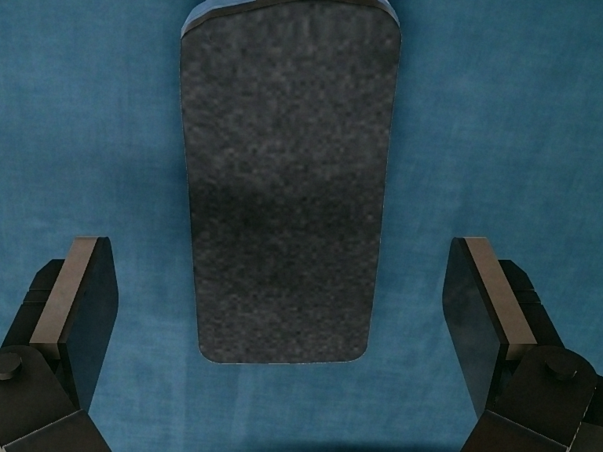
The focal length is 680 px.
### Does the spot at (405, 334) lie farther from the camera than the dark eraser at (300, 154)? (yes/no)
yes

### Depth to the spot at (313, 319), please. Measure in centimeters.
20.9 cm

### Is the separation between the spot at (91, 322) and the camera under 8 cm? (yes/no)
no

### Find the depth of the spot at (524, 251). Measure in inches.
8.9 in

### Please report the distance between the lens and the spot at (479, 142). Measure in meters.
0.205 m

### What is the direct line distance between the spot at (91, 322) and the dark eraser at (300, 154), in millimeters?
70 mm

